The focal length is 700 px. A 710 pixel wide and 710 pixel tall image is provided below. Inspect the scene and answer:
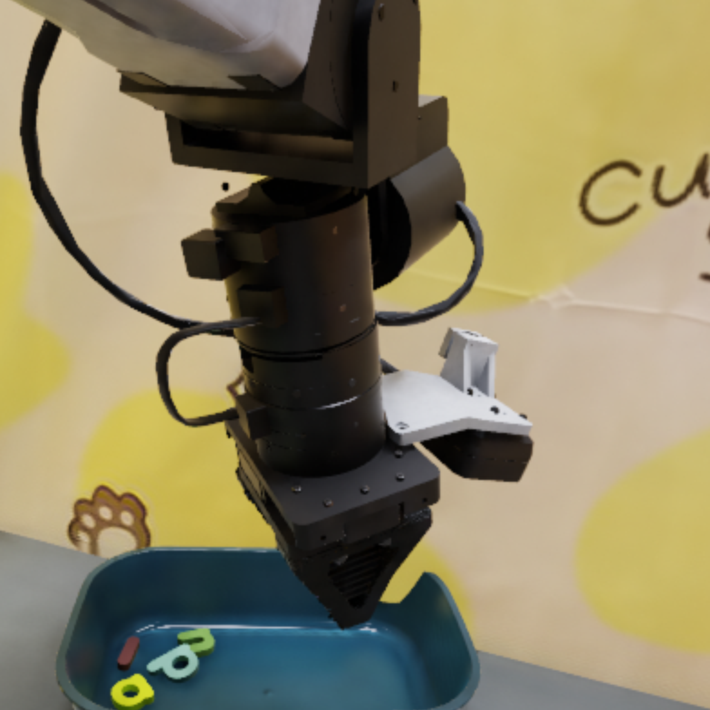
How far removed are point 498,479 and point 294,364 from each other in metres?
0.122

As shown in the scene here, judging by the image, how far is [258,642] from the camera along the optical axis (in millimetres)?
494

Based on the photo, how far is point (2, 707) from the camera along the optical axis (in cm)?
41.0

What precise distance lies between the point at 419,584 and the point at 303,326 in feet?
1.046

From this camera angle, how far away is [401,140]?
23.8 centimetres

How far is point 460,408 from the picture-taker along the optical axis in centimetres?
30.8

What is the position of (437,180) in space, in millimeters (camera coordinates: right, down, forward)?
(34, -72, 310)

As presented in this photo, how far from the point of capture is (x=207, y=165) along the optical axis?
25.1 centimetres

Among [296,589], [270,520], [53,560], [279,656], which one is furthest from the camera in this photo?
[53,560]

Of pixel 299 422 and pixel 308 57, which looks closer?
pixel 308 57

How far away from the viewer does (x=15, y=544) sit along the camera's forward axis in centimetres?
58.4

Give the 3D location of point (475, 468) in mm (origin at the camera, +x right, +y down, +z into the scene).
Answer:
(53, 52, 313)

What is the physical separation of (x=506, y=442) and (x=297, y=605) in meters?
0.275

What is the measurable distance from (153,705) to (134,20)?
0.406 meters

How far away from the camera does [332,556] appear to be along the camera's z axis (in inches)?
11.06

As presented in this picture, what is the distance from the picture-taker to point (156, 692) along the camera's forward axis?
0.433 meters

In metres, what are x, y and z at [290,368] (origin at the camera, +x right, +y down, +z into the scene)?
(-0.025, 0.006, 0.261)

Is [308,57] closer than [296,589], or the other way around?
[308,57]

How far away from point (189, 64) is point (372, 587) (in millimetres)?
234

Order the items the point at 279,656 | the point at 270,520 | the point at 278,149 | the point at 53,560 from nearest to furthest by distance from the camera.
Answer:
the point at 278,149 < the point at 270,520 < the point at 279,656 < the point at 53,560

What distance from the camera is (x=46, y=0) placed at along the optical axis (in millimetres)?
156

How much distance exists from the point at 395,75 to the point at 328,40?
32 mm

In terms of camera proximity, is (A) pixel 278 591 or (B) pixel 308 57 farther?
(A) pixel 278 591
